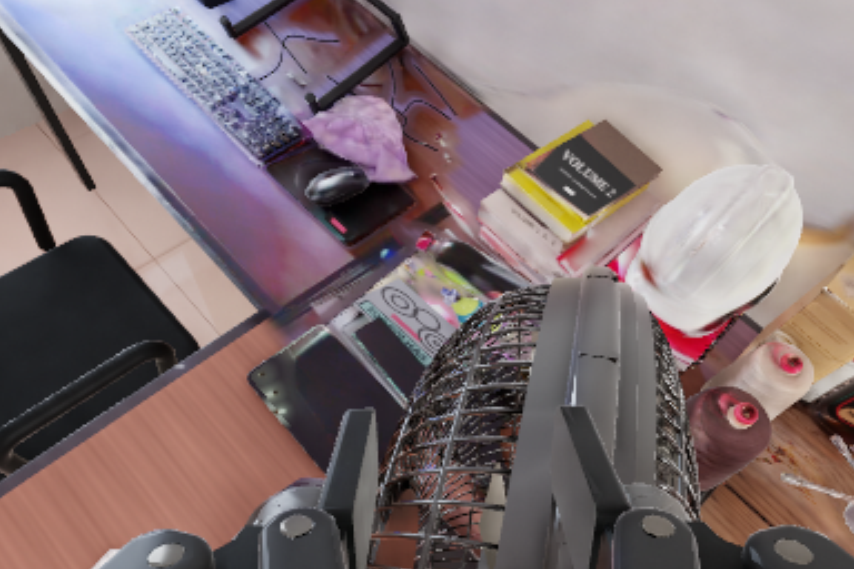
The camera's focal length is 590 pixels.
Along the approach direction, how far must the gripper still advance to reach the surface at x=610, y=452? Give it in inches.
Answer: 2.8 in
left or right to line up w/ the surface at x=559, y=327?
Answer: right
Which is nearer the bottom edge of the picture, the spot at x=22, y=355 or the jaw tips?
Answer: the jaw tips
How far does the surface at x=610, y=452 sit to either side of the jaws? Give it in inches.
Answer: right 2.3 in
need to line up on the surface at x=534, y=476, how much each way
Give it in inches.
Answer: right 1.2 in, then down 2.5 in
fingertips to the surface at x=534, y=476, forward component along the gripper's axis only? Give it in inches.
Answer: 2.8 in
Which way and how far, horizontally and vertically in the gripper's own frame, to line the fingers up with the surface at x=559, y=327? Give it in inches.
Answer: right 2.1 in, then down 1.3 in
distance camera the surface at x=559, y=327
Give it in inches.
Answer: 11.4 in
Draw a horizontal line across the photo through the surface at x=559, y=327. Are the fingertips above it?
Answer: no
